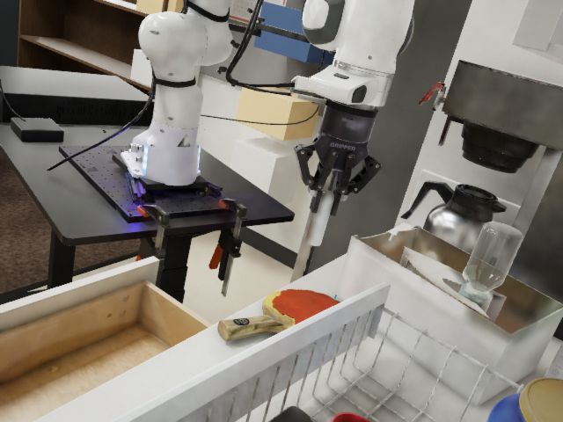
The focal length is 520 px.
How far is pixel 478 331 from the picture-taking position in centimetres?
73.5

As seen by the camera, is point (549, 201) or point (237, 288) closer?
point (549, 201)

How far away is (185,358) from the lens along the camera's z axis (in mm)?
698

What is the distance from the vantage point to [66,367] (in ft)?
2.801

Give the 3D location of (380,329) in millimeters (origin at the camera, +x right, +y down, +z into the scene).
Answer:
(165, 198, 867)

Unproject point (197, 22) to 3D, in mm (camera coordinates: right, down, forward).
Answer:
(-185, -415, 1140)

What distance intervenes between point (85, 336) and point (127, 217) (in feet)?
0.990

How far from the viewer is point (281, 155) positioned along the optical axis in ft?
8.274

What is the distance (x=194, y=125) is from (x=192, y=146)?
53mm

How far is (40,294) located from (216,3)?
2.267ft

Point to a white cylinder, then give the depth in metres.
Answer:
[317,218], 0.808 metres

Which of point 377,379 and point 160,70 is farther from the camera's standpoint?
point 160,70

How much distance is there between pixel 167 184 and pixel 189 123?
15.5 centimetres

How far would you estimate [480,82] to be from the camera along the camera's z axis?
3.285ft

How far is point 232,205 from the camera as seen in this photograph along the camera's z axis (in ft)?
4.122

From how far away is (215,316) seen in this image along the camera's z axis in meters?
2.302

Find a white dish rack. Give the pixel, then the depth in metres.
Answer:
[202, 401], 0.480 metres

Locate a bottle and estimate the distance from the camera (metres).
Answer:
(479, 274), 0.777 metres

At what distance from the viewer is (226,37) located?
120.1 cm

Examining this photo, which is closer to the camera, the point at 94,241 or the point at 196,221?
the point at 94,241
